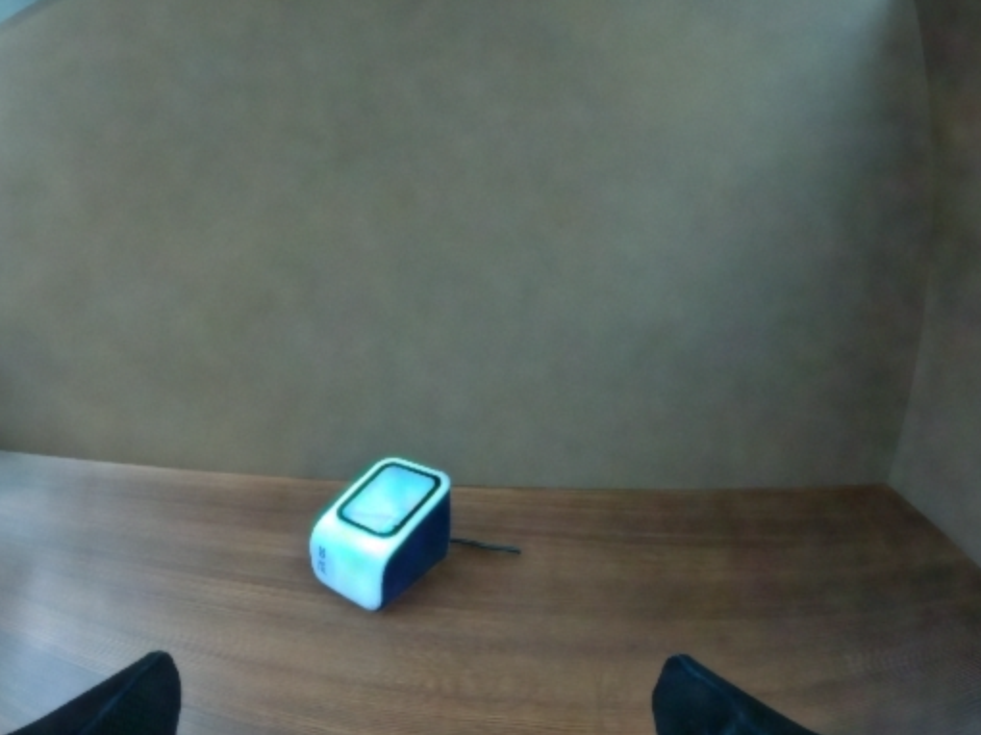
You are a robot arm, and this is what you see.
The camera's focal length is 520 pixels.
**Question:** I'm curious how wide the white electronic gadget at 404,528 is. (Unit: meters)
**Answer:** That'd be about 0.10 meters.

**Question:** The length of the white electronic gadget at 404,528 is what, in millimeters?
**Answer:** Probably 143 millimeters.

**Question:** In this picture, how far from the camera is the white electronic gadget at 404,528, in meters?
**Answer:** It's about 0.42 meters away.

